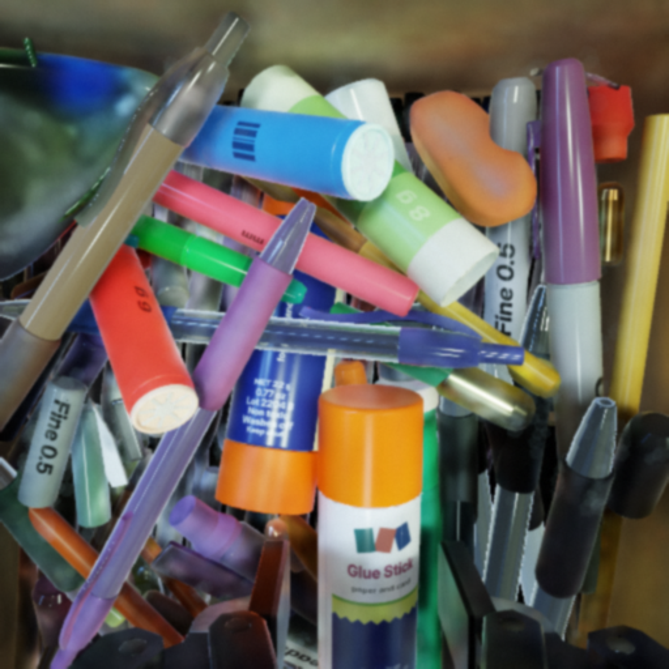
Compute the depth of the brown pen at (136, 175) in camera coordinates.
approx. 127 mm
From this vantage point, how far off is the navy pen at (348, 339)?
approx. 141 mm
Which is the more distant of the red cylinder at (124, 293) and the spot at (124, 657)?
the red cylinder at (124, 293)
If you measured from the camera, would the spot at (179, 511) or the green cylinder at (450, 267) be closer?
the green cylinder at (450, 267)
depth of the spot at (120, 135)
approx. 139 mm
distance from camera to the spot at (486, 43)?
approx. 151 mm
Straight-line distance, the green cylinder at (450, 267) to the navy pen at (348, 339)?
approx. 29 mm
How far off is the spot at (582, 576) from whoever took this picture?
approx. 144 mm
